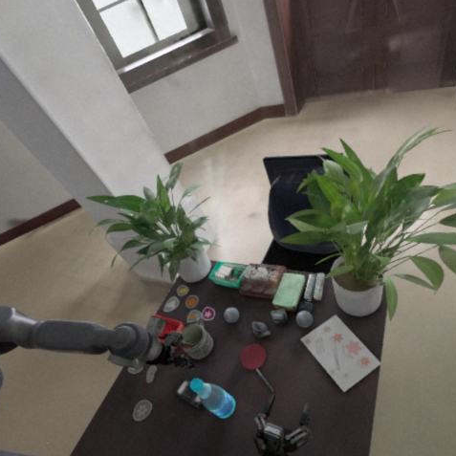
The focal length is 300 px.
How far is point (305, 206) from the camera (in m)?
1.358
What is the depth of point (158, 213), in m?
1.053
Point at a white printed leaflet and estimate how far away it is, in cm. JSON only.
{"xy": [342, 350], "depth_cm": 93.7}
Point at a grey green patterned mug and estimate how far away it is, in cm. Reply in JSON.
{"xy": [193, 336], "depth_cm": 111.2}
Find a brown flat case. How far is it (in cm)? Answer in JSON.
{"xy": [251, 288], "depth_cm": 115.8}
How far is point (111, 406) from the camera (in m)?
1.052
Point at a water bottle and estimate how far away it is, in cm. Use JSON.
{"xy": [213, 401], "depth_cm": 81.7}
